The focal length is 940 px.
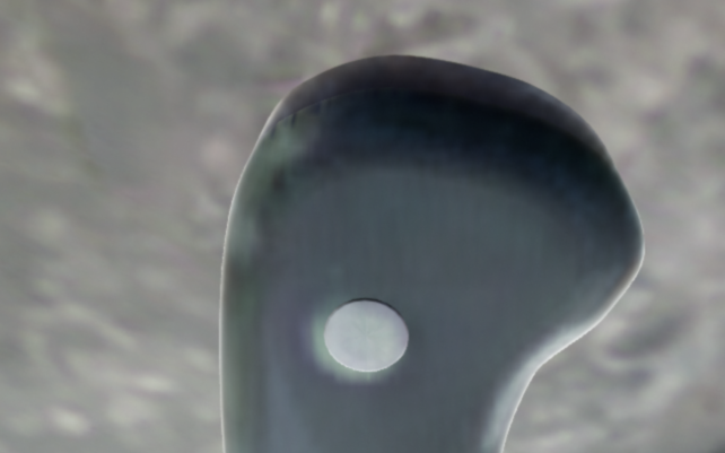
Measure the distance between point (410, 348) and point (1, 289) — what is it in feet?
0.397

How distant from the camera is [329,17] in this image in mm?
148

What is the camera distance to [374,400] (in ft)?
0.244

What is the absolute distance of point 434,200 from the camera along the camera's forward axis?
0.067 meters

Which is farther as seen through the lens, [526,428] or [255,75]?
[526,428]

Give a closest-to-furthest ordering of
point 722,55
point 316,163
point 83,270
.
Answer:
1. point 316,163
2. point 722,55
3. point 83,270

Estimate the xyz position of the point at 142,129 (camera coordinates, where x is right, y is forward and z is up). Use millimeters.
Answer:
(-37, 157, 16)

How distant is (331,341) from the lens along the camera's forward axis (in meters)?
0.072

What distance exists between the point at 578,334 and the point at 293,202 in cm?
2.4

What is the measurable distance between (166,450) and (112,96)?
71mm

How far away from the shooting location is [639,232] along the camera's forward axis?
70mm

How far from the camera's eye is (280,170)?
67 millimetres

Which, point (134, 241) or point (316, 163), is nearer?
point (316, 163)

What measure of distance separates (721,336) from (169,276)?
0.324ft

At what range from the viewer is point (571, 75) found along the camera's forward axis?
14.9 centimetres

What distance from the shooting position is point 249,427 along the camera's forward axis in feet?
0.251

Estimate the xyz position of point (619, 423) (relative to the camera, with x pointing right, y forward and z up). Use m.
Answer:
(0.048, 0.175, -0.037)
